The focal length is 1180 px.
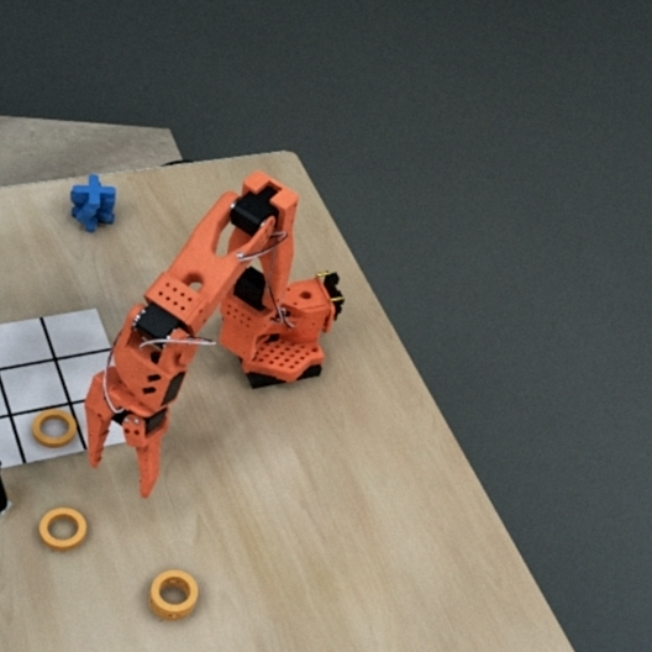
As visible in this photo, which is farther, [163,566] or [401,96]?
[401,96]

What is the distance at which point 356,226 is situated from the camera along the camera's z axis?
8.353 feet

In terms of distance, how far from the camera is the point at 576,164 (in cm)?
283.6

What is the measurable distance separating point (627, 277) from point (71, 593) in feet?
5.98

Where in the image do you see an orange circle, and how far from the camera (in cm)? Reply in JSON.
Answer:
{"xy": [54, 441], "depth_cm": 114.8}

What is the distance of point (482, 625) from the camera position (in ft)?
3.65

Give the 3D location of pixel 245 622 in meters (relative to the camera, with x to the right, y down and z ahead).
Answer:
(-0.074, 0.272, 1.069)

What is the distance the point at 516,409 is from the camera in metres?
2.29

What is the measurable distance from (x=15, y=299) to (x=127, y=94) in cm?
150.7

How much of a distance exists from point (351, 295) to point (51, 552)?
47.1 centimetres

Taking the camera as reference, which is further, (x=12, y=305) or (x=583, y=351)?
(x=583, y=351)

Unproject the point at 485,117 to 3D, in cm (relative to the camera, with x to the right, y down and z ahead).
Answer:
(39.1, -50.8, 289.0)

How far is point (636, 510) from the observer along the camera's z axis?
2.18 m

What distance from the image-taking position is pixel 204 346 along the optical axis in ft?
4.19

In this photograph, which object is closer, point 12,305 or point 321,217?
point 12,305

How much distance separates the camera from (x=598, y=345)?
2.45 metres

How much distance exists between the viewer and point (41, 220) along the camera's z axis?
1.36 metres

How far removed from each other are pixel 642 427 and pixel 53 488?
4.877 feet
